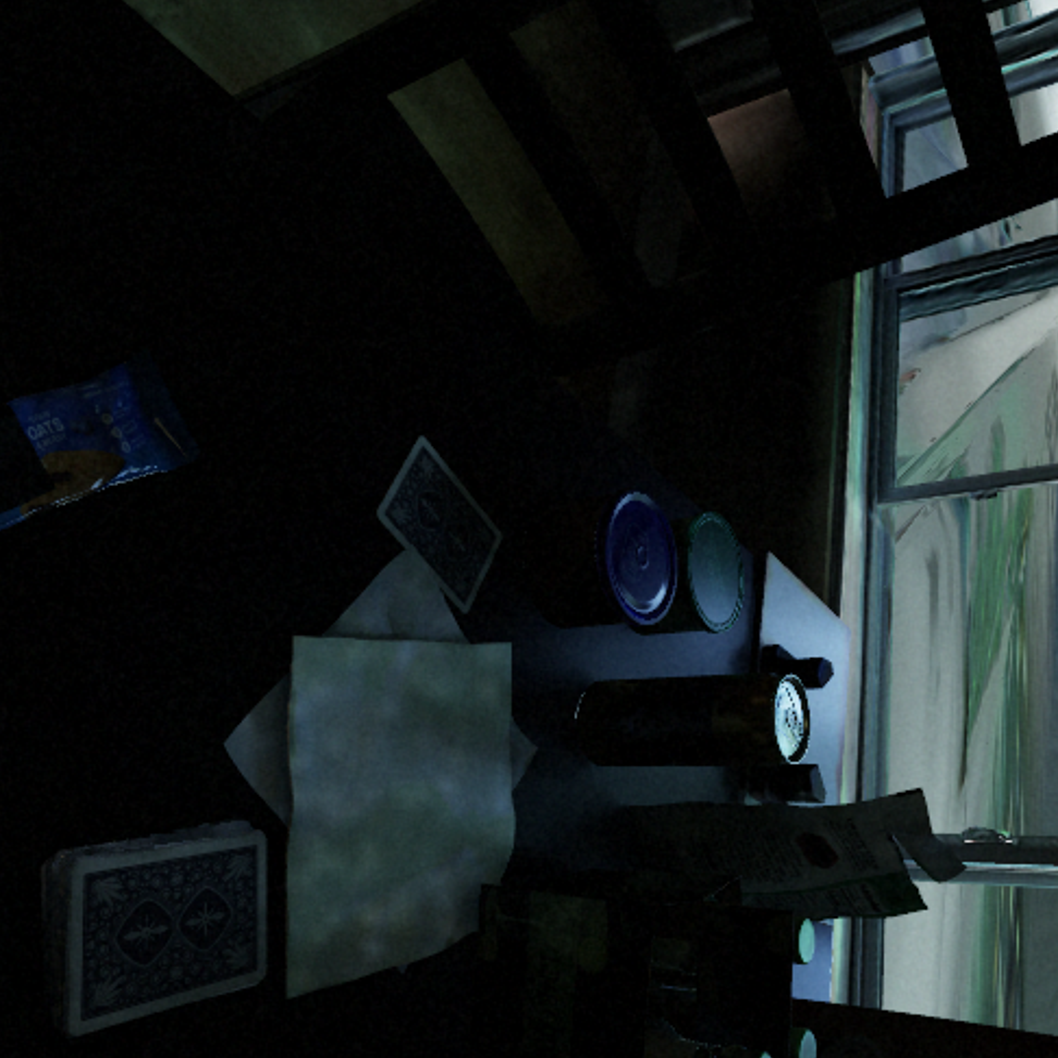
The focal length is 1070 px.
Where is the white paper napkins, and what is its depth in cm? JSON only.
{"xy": [412, 760], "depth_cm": 56.5}
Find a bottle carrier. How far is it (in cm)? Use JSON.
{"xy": [551, 1000], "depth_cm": 56.9}
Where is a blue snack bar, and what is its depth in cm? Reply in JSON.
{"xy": [90, 449], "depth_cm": 42.2}
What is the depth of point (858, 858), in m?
0.710
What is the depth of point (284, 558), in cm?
51.8
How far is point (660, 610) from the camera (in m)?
0.693
